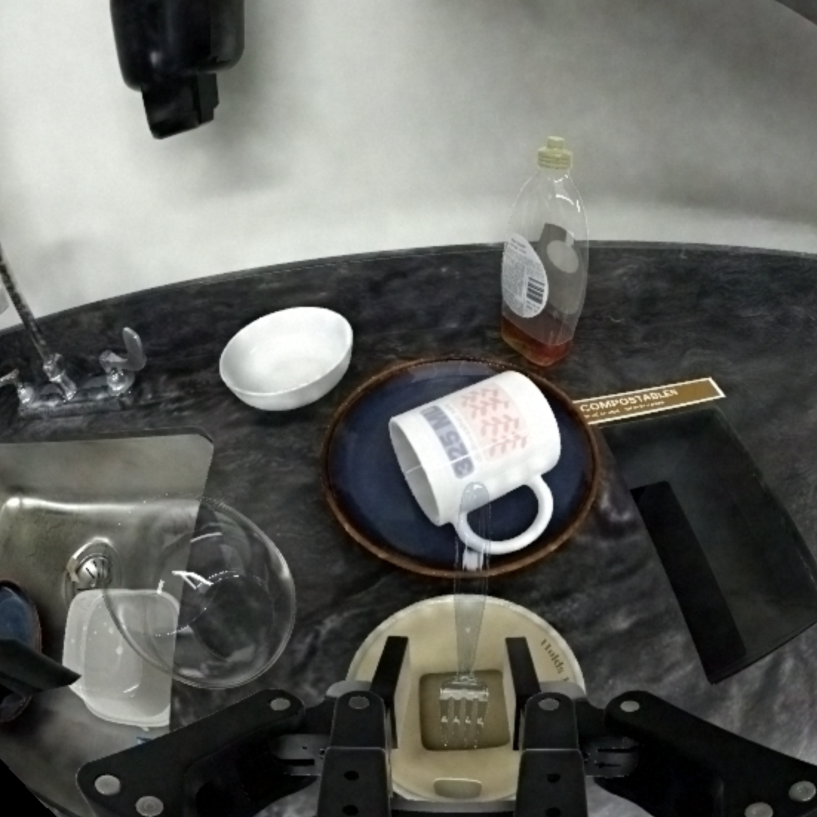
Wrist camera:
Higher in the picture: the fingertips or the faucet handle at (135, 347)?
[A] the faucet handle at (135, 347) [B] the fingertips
A
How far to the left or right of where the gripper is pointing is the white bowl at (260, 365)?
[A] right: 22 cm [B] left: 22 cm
B
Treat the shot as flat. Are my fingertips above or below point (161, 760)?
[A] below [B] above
B
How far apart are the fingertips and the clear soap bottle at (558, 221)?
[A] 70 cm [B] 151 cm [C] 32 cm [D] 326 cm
C
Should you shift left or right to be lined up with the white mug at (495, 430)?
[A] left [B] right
B
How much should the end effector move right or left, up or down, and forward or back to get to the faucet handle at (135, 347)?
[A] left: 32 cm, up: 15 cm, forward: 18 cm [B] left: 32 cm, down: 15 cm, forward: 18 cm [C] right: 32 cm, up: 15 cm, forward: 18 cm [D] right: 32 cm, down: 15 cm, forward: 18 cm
A
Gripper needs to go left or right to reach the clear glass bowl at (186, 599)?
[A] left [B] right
A
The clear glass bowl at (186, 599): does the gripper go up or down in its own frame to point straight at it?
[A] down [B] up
A
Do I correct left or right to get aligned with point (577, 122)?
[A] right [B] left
A
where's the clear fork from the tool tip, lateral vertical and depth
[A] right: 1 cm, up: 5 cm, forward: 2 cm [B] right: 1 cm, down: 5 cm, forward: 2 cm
A
